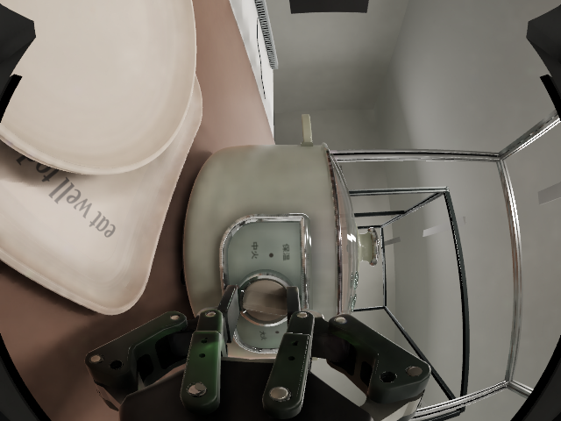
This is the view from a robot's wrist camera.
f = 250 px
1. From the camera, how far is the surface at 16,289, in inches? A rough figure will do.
2 inches
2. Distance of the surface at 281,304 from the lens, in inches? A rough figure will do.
6 inches
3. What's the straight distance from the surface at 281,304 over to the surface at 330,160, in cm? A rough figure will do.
12 centimeters
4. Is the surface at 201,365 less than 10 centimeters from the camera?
Yep
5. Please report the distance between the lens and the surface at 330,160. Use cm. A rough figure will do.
20 centimeters
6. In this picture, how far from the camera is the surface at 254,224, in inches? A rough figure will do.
7 inches
